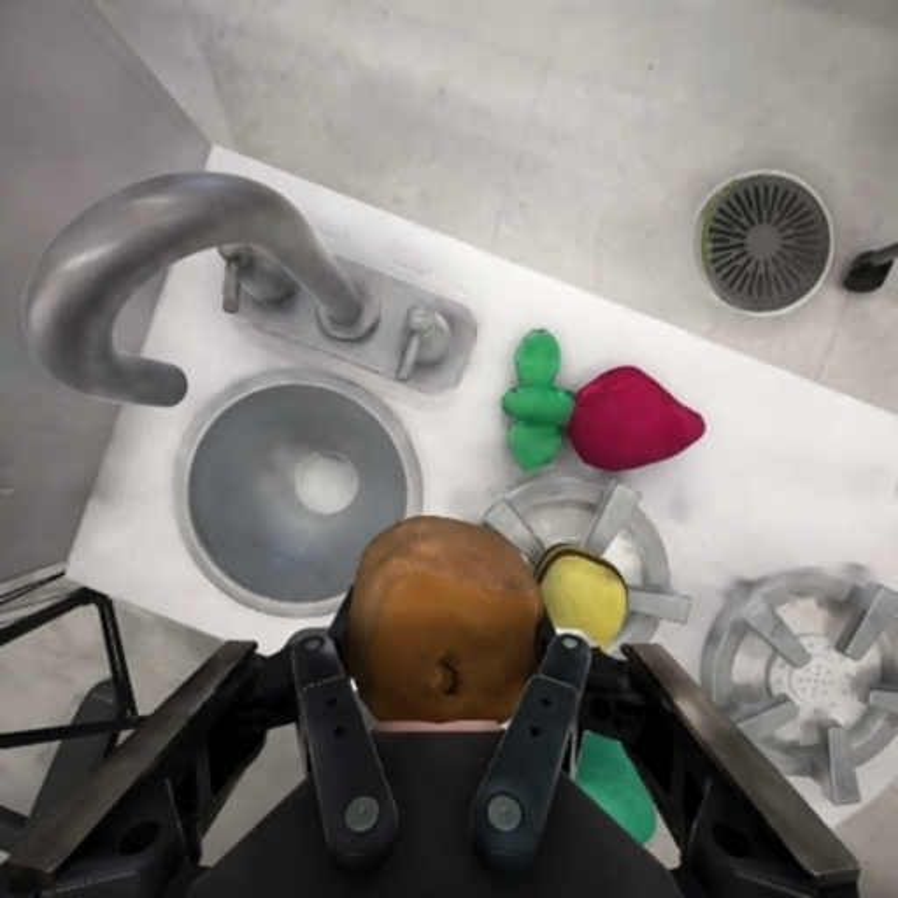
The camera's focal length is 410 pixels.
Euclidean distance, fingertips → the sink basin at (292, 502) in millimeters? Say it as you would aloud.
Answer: two hundred millimetres
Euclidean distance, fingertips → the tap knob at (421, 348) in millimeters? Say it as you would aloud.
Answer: one hundred thirty millimetres
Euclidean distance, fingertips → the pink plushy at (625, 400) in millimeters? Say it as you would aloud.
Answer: one hundred forty-three millimetres
